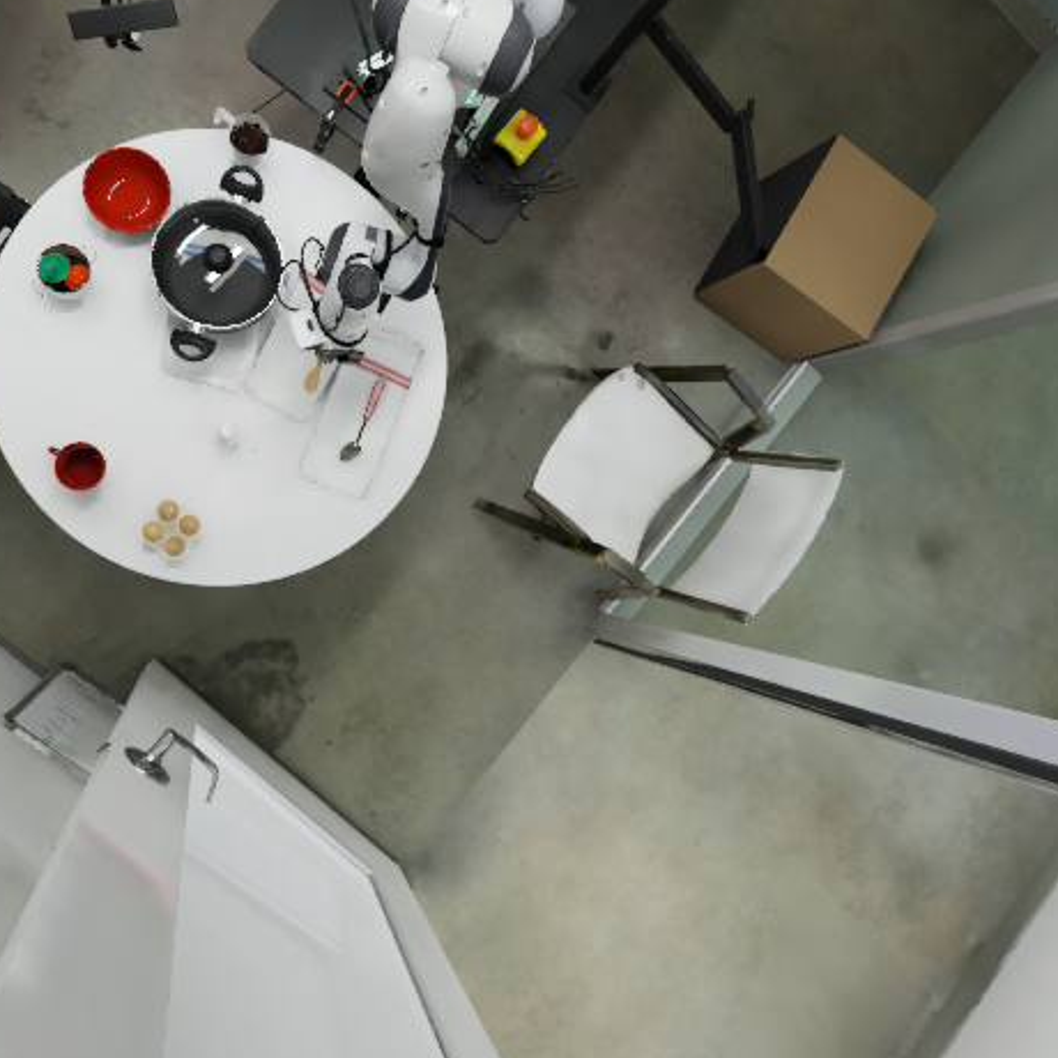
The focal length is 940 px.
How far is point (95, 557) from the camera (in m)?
2.47
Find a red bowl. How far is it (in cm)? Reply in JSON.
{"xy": [125, 178], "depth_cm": 181.1}
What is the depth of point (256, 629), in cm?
255.1
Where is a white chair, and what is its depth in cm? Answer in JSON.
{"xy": [647, 458], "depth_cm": 239.5}
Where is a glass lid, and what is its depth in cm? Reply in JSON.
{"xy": [233, 263], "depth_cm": 172.4}
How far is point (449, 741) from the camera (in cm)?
265.9
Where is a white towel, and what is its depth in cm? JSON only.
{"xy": [399, 364], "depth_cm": 191.3}
